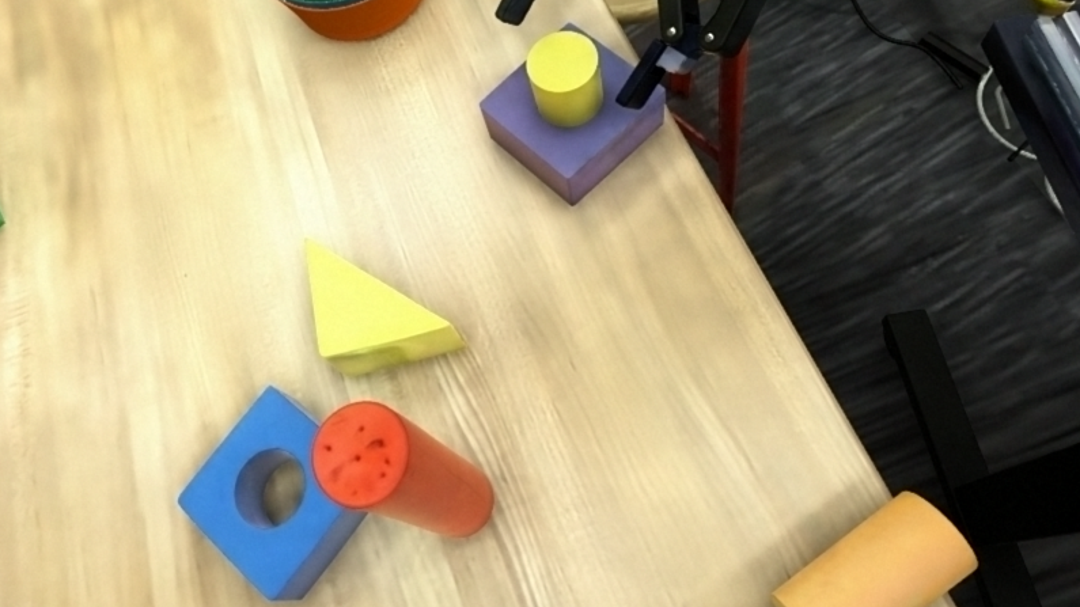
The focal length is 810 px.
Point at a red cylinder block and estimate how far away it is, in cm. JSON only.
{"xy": [458, 494], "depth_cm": 35.0}
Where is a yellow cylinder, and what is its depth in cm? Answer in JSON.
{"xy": [575, 64], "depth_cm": 42.8}
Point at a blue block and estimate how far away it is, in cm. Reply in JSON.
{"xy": [219, 503], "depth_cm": 41.1}
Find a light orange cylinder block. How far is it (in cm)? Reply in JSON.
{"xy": [910, 549], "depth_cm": 33.4}
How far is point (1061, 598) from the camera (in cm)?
113.5
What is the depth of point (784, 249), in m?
1.431
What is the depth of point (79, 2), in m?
0.647
